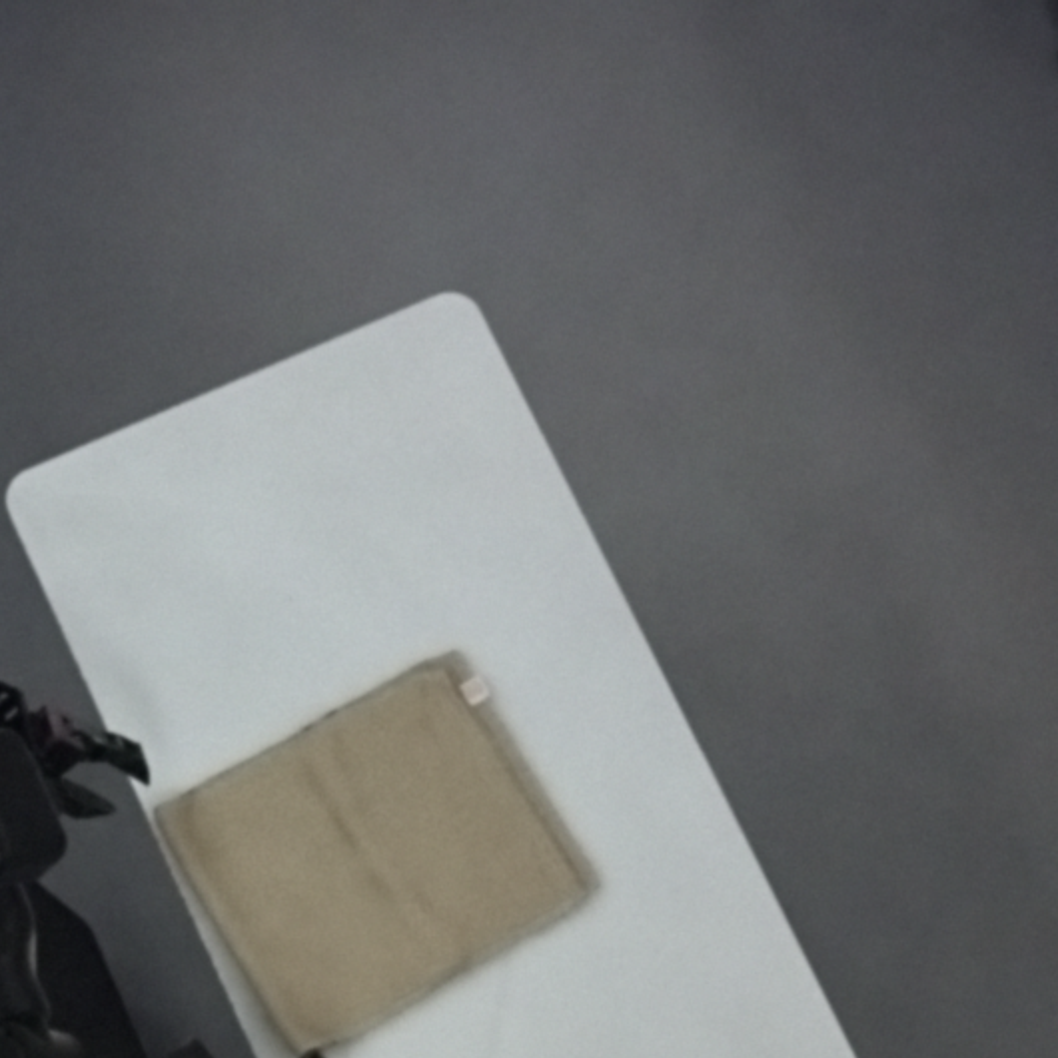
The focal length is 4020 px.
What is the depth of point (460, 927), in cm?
446.6
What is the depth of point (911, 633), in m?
5.402
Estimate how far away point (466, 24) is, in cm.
570.5
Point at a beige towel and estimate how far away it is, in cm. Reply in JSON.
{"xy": [370, 819], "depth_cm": 450.5}
